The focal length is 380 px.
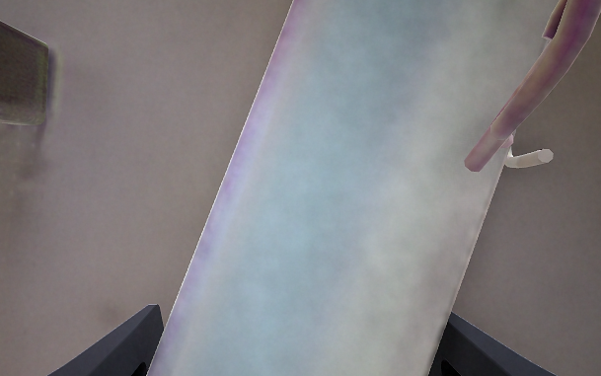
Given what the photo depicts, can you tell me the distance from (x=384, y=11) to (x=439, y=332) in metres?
0.076

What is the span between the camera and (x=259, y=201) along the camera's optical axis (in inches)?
3.59

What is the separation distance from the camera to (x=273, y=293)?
8.9cm

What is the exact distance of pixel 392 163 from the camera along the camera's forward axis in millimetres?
91

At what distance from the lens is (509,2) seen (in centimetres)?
9.3

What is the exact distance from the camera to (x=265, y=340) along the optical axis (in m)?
0.088

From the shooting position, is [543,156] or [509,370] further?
[543,156]

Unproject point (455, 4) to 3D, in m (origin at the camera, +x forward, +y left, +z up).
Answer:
(0.093, -0.037, 0.044)

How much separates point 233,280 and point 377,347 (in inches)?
1.43

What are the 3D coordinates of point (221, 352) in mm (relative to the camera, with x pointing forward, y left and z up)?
(88, 19, -39)

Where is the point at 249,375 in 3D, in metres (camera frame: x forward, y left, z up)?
(0.088, 0.012, -0.043)

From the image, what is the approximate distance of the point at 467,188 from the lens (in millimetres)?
89

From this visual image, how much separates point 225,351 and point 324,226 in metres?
0.037

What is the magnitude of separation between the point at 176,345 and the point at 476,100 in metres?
0.091

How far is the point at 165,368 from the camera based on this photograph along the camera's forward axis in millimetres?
89

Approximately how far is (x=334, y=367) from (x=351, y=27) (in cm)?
8.0

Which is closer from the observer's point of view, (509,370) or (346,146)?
(509,370)

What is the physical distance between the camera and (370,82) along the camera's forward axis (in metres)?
0.092

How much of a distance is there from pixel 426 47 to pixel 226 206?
0.200 feet

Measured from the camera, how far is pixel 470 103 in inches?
3.58
